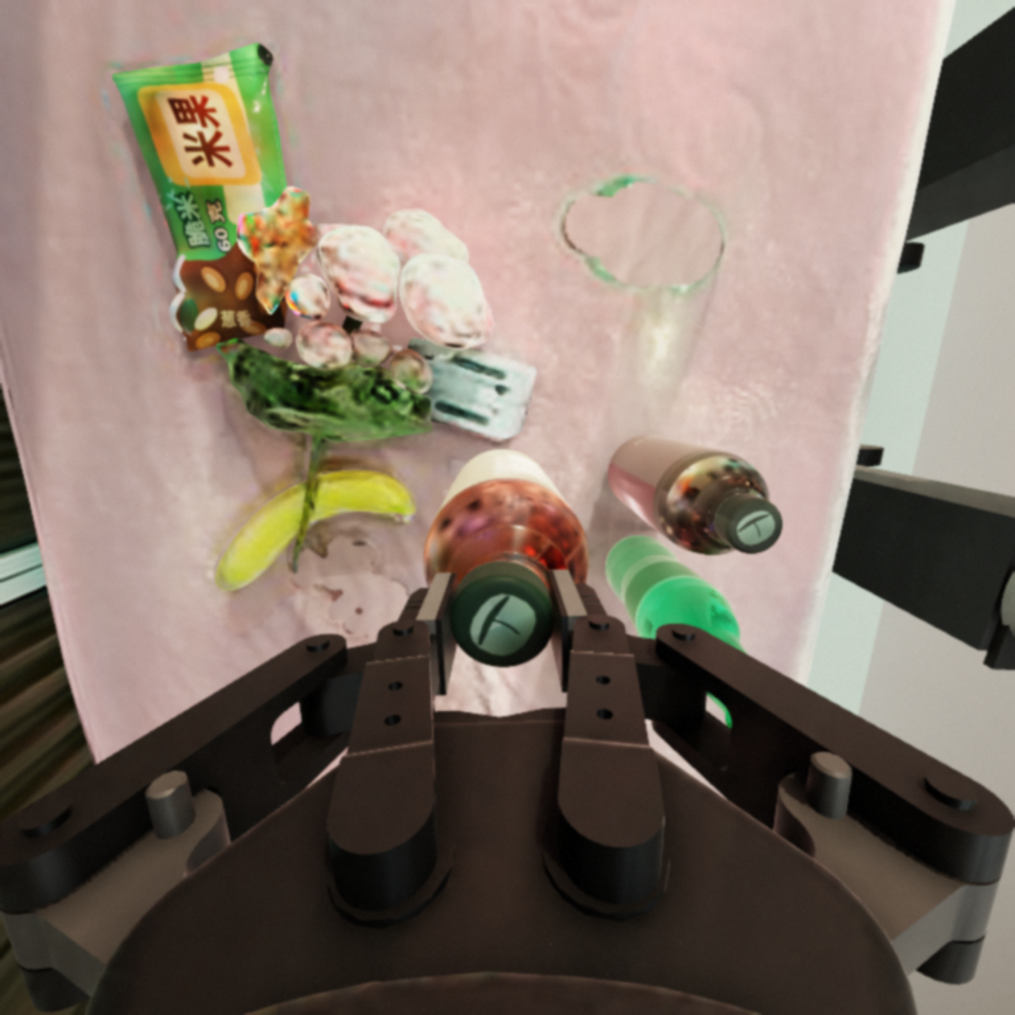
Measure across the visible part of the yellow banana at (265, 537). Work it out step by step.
Real size ~ 3.7 cm
Opposite edges: (248, 520), (281, 552)
Size in pixels = sqrt((281 - 248)**2 + (552 - 520)**2) = 46 px
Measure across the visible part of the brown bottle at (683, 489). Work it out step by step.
Real size ~ 5.9 cm
Opposite edges: (655, 529), (712, 448)
Size in pixels = sqrt((712 - 655)**2 + (529 - 448)**2) = 99 px
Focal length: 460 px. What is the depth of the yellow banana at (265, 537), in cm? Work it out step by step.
Distance from the camera = focal length * real size / size in pixels = 460 * 3.7 / 46 = 37.0 cm
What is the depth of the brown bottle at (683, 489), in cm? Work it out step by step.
Distance from the camera = focal length * real size / size in pixels = 460 * 5.9 / 99 = 27.4 cm
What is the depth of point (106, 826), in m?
0.062
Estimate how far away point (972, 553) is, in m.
0.480
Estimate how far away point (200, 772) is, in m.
0.073
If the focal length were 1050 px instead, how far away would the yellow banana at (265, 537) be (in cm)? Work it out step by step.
Distance from the camera = focal length * real size / size in pixels = 1050 * 3.7 / 46 = 84.5 cm
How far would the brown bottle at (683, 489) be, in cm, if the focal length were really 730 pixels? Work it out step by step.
Distance from the camera = focal length * real size / size in pixels = 730 * 5.9 / 99 = 43.5 cm
